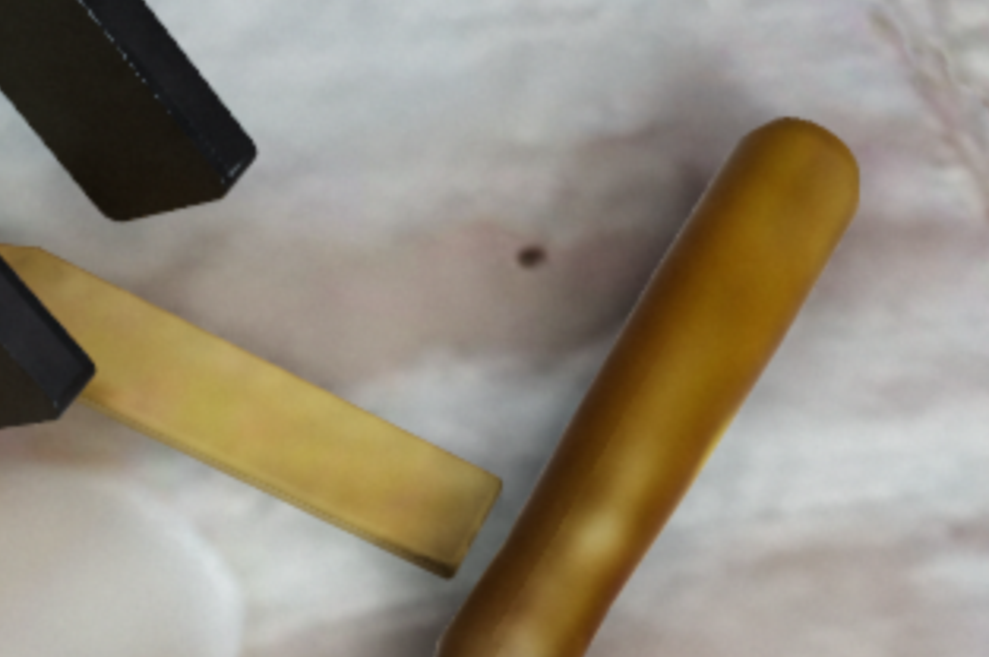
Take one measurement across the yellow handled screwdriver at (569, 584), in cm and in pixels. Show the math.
Physical size ≈ 1.3 cm
Edges: (502, 545), (609, 607)
Size in the image = sqrt((609 - 502)^2 + (607 - 545)^2) = 124 px
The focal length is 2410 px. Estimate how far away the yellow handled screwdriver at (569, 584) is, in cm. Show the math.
Depth = focal length * physical size / size in the image = 2410 * 1.3 / 124 = 25.3 cm
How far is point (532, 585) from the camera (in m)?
0.24
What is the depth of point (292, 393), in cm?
26.6
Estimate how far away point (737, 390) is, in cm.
26.6
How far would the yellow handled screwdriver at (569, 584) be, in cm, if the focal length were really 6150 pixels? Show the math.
Depth = focal length * physical size / size in the image = 6150 * 1.3 / 124 = 64.5 cm
